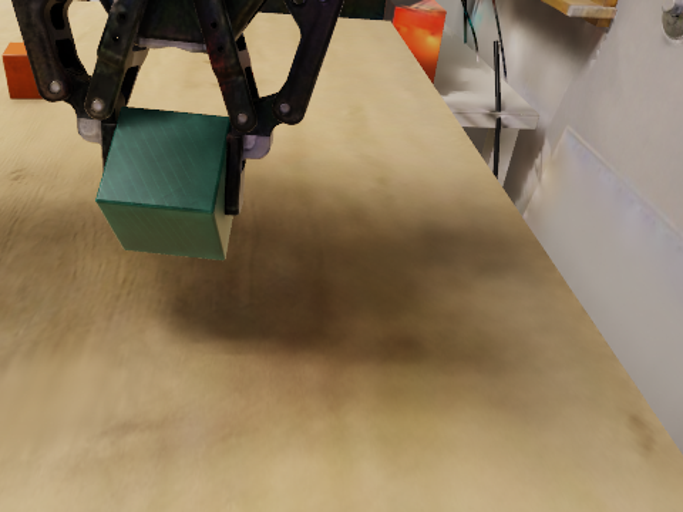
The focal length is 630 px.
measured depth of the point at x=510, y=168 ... 129.3 centimeters.
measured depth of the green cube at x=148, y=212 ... 26.2 centimeters.
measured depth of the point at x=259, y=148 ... 27.7 centimeters.
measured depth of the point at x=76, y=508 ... 22.5 centimeters.
